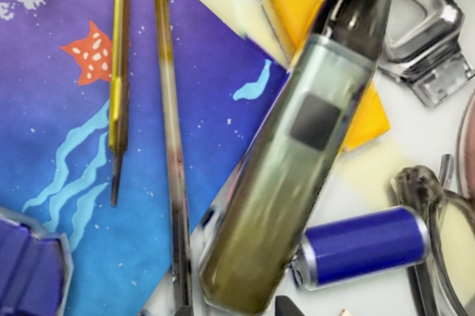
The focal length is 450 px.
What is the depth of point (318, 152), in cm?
14.2
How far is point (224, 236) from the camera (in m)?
0.141
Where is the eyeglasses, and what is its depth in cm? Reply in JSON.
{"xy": [448, 232], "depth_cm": 16.3}
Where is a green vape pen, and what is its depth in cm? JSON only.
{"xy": [271, 173], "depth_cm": 14.1}
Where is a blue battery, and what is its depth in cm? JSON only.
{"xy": [364, 250], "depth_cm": 14.9}
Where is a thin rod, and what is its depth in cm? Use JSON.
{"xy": [161, 20], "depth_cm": 14.6}
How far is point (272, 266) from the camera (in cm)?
14.2
